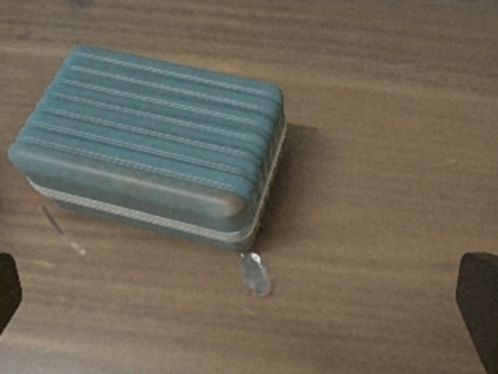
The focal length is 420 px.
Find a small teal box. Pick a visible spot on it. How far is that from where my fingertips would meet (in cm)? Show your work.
Where the fingertips would meet: pixel (238, 280), depth ≈ 8.4 cm
Small teal box: pixel (193, 140), depth ≈ 18.2 cm
Ahead = object depth - fingertip depth = 18.2 - 8.4 = 9.8 cm
Right of the fingertips ≈ -3.0 cm
Down from the fingertips ≈ -5.1 cm
Total distance = sqrt(ahead^2 + right^2 + down^2) = sqrt(9.8^2 + (-3.0)^2 + (-5.1)^2) = 11.4 cm
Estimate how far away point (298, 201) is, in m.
0.226
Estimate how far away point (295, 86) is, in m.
0.257
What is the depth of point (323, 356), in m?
0.194
